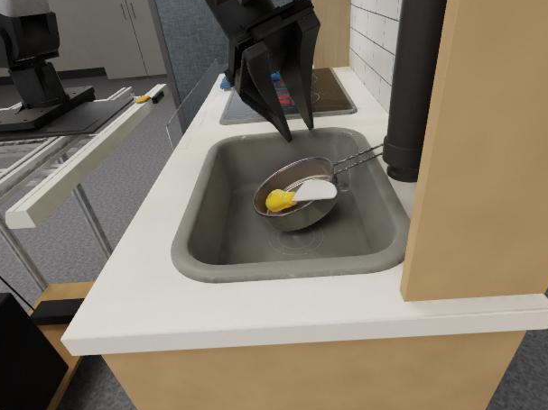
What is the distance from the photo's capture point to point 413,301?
0.193m

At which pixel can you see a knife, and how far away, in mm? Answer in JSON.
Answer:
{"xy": [323, 192], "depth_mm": 303}

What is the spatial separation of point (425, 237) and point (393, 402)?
16.5 cm

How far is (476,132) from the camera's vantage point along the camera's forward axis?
13.5cm

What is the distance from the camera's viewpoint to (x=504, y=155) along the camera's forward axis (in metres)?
0.140

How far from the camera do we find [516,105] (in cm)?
12.9

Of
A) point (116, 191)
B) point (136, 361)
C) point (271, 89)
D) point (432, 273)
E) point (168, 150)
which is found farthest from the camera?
point (168, 150)

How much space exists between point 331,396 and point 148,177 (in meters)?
1.691

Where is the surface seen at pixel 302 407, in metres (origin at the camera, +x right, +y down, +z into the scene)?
(0.023, 0.159, 0.262)

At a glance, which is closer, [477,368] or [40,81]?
[477,368]

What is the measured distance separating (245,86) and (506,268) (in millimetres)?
289

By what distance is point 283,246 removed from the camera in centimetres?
34.2

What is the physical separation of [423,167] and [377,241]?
155 millimetres

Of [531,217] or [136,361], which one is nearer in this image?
[531,217]

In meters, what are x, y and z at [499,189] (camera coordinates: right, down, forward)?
(0.103, -0.007, 0.150)

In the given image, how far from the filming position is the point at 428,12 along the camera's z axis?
0.142 m

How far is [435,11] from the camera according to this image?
0.463ft

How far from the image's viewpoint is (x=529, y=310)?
0.181 metres
